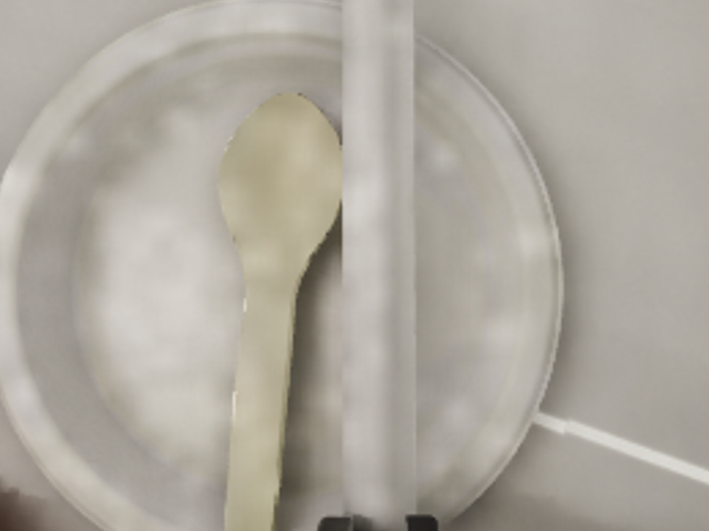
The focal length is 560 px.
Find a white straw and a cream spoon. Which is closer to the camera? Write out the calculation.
White straw: at (376, 307), depth ~ 11.4 cm
Cream spoon: at (255, 173), depth ~ 15.5 cm
Depths: 11.4 < 15.5
Closer to the camera: white straw
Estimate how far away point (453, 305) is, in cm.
15.8
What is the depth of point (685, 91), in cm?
16.1
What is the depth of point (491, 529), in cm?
15.8
